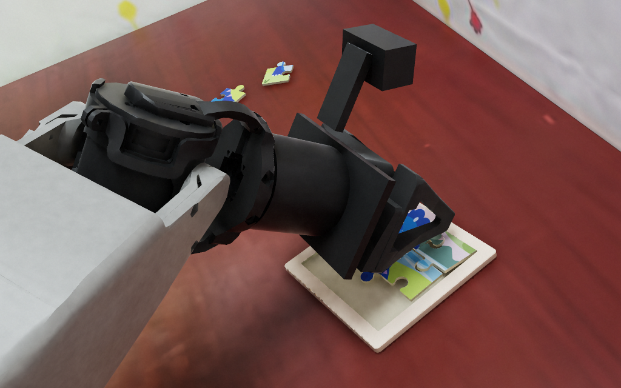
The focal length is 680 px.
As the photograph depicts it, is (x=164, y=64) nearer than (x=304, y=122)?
No

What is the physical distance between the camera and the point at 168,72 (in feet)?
2.62

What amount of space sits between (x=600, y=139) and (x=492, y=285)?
6.32 inches

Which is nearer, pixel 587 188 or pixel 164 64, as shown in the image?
pixel 587 188

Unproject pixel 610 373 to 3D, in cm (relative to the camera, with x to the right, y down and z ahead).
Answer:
(16.6, 9.9, 37.7)

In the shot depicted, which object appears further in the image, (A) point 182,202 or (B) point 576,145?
(B) point 576,145

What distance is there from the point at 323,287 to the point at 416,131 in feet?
0.60

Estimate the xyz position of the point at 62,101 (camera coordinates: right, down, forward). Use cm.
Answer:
(-29.8, -11.1, 82.0)

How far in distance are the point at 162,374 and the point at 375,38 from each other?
0.26 m

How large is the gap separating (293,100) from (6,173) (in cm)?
41.5

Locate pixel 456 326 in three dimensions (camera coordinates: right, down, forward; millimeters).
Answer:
(91, 83, 428)

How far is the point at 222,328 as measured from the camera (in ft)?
1.57

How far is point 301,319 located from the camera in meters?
0.47

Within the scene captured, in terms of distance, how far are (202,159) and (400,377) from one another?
0.18 m

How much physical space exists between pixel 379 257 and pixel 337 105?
0.311 feet

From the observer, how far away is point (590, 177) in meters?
0.49

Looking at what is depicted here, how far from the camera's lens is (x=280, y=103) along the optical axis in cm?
68.0

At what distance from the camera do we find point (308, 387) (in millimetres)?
425

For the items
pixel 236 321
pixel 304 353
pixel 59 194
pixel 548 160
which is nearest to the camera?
pixel 59 194

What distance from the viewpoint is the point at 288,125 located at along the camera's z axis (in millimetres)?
648

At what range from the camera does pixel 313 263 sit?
0.50m

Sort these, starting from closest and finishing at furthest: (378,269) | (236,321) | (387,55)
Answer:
1. (387,55)
2. (378,269)
3. (236,321)

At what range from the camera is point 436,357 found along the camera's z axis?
41.5cm
